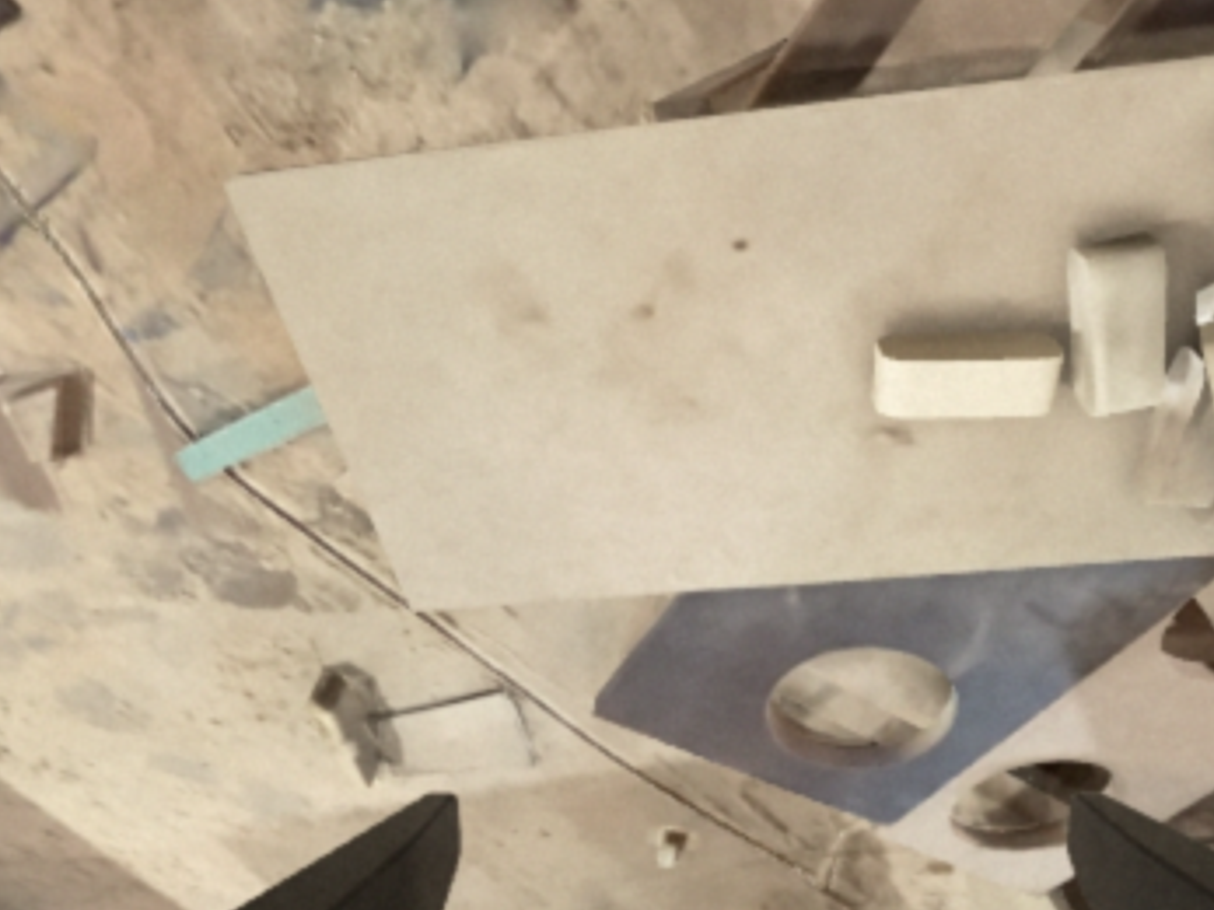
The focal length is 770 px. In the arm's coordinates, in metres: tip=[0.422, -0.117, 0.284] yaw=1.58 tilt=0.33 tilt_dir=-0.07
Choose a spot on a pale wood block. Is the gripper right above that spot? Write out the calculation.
Pale wood block: pixel (907, 372)
Spot straight below the gripper: (751, 282)
Gap right in the picture ≈ 0.054 m
Gap up in the picture ≈ -0.024 m
Picture right, in the arm's axes = (cos(yaw), sin(yaw)) = (cos(1.58), sin(1.58)) = (-0.009, 1.000)
Picture up, in the arm's axes = (-sin(yaw), cos(yaw)) = (-1.000, -0.009)
Move = gap right × picture right + gap up × picture up = 0.054 × (-0.009, 1.000) + (-0.024) × (-1.000, -0.009) = (0.024, 0.054) m
New position = tip + move = (0.422, -0.117) + (0.024, 0.054) = (0.446, -0.063) m
Distance to move = √(0.024² + 0.054²) = 0.059 m
Lined up (within 0.02 m)? 0.059 ≥ 0.02, so no
